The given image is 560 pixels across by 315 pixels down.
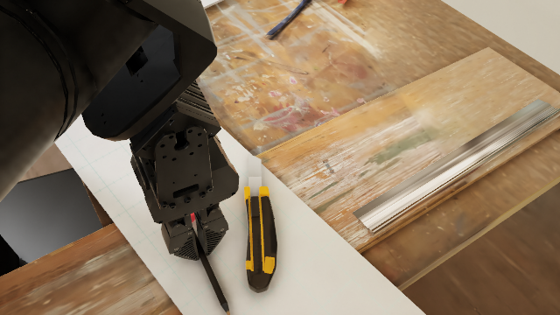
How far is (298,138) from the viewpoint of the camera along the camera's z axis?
65.7cm

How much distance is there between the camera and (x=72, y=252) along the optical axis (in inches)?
20.64

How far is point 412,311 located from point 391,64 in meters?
0.458

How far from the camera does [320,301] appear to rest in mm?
491

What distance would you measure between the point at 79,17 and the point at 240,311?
1.217 feet

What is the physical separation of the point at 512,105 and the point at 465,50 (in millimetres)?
162

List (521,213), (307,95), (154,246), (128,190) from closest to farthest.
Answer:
(154,246)
(128,190)
(307,95)
(521,213)

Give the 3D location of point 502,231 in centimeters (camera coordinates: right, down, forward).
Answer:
(71.8, 23.8, 144.0)

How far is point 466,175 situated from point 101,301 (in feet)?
1.612

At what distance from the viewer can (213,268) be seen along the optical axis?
51.2 centimetres

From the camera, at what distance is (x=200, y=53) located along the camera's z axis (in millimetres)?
235

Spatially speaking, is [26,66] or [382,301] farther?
[382,301]

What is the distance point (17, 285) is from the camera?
0.495 m

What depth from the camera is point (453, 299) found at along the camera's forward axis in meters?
1.281

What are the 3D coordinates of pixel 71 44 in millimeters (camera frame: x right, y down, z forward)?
(-91, -49, 195)

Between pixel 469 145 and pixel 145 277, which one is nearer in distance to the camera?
pixel 145 277

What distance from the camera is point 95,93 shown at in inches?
9.22

